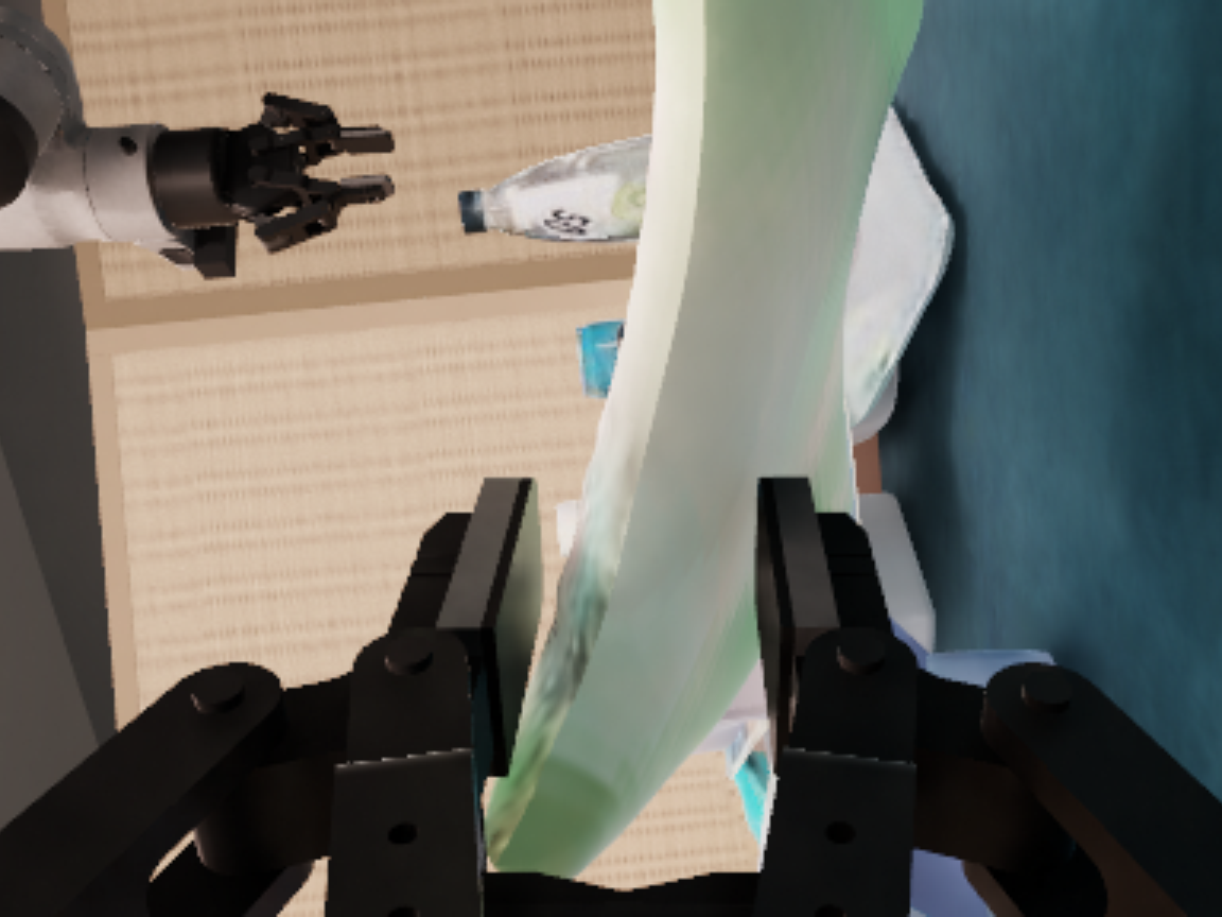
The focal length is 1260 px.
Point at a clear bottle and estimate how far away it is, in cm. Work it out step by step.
Pixel: (568, 192)
Edges: (566, 156), (566, 241)
Apparent size = 241 − 156 = 85 px
Physical size ≈ 5.4 cm
Depth = focal length × physical size / apparent size = 1260 × 5.4 / 85 = 80.0 cm
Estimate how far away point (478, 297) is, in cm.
200.2
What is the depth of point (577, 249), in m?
2.009
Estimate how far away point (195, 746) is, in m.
0.122
